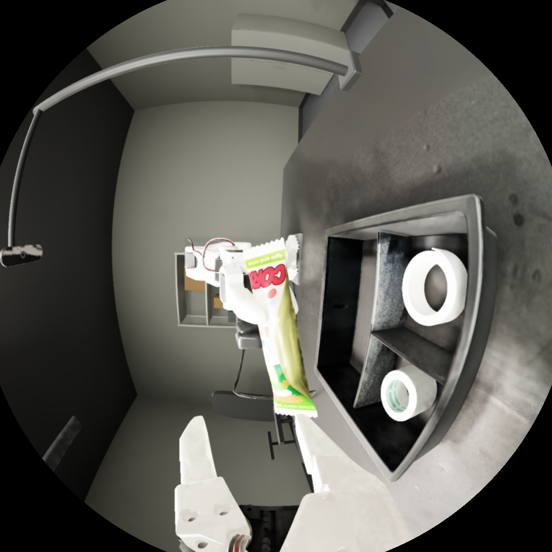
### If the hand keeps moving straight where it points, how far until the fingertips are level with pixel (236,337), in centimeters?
16.4

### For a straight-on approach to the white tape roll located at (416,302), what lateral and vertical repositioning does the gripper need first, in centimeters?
10.2 to the right / 6.9 up

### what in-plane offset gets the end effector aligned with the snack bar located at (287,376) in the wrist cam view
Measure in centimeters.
1.3 to the right / 0.8 up

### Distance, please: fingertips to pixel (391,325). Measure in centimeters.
11.4

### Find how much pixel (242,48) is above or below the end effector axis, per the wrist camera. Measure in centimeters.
38.4 up

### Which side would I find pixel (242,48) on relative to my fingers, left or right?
left

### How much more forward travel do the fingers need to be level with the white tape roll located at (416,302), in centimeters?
1.6

